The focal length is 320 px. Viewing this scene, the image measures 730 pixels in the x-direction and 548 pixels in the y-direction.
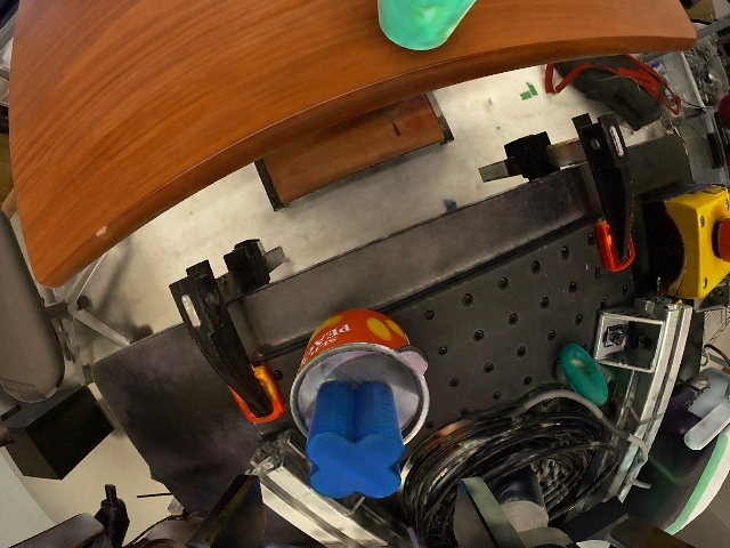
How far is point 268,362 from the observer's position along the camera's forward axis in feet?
0.629

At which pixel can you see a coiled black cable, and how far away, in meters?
[455, 452], 0.182 meters

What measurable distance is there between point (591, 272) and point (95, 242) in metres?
0.324

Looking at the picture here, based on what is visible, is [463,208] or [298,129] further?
[463,208]

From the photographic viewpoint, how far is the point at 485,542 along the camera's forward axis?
0.053 metres

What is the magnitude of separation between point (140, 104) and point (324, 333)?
16.5cm

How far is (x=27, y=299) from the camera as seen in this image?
43.0 cm

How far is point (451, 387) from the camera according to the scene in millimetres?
198

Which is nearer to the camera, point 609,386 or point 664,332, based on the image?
point 664,332

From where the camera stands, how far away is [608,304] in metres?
0.191

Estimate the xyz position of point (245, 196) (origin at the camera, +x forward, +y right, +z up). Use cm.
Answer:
(88.2, -34.8, 22.5)

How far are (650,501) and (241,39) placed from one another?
0.525m

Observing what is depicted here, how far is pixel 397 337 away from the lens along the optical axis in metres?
0.158

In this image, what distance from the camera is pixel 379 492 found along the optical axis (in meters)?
0.110

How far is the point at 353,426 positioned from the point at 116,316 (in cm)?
123.5

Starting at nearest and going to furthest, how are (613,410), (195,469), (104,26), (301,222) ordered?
(104,26) < (613,410) < (195,469) < (301,222)

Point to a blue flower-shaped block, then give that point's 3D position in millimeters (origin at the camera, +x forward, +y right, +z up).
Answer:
(366, 458), at (107, 1, -68)

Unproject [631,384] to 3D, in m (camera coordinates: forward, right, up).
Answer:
(0.185, 0.212, -0.088)

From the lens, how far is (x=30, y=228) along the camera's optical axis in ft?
0.465

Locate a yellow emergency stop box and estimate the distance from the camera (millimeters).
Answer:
(692, 226), 144 millimeters
